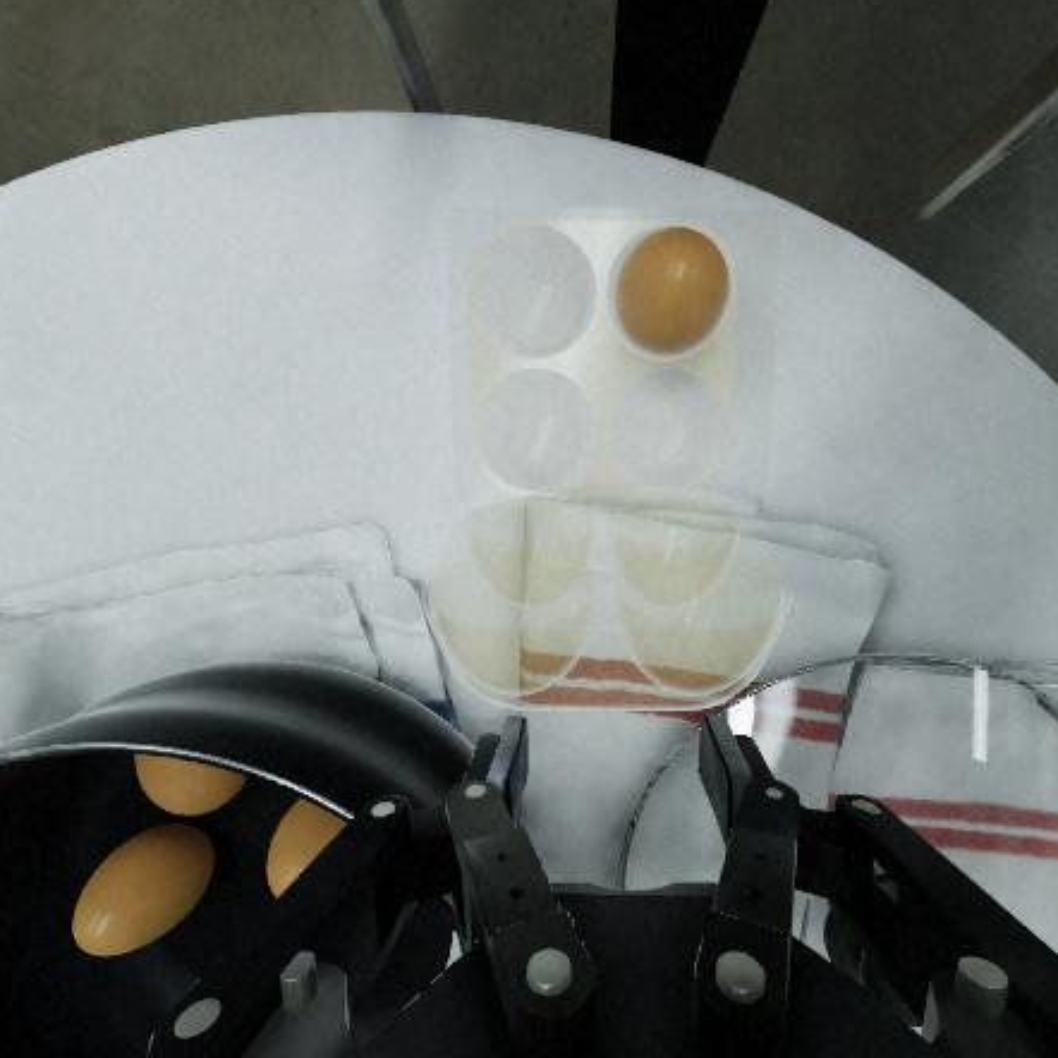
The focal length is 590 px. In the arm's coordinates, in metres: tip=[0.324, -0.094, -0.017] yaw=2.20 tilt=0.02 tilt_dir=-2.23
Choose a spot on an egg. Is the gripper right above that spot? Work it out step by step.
Egg: pixel (669, 321)
Spot straight below the gripper: (606, 649)
Gap right in the image ≈ 0.019 m
Gap up in the image ≈ 0.130 m
Image right, in the arm's axes = (cos(yaw), sin(yaw)) = (cos(2.20), sin(2.20)) = (-0.589, 0.808)
Image up, in the arm's axes = (-sin(yaw), cos(yaw)) = (-0.808, -0.589)
Move = gap right · image right + gap up · image up = 0.019 · (-0.589, 0.808) + 0.130 · (-0.808, -0.589) = (-0.116, -0.061) m
Goal = tip + move = (0.324, -0.094) + (-0.116, -0.061) = (0.208, -0.155) m
Length of the move = √((-0.116)² + (-0.061)²) = 0.131 m
Lined up (within 0.02 m)? 0.131 ≥ 0.02, so no
